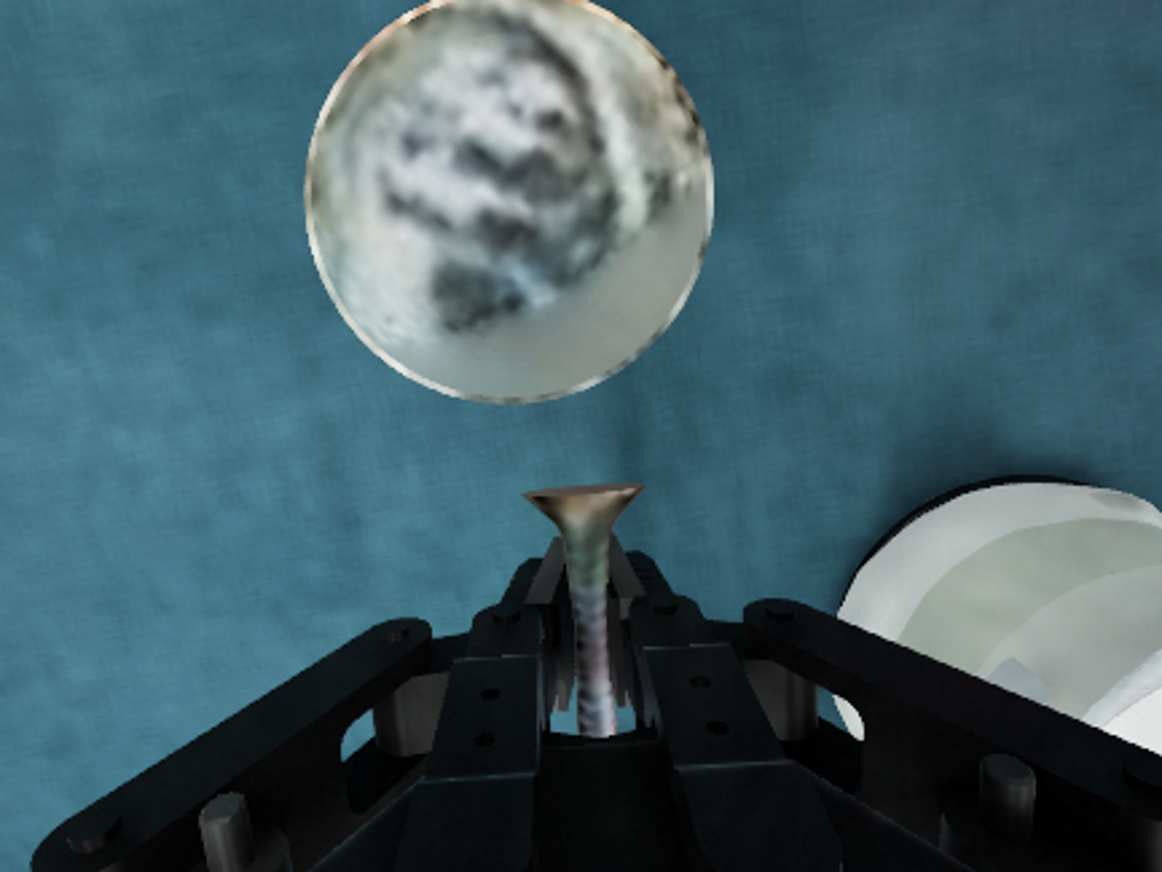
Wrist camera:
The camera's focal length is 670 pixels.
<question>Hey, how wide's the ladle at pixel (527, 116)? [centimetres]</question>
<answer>7.4 cm, roughly.</answer>
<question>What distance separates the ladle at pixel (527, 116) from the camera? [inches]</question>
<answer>I'd estimate 5.4 in.</answer>
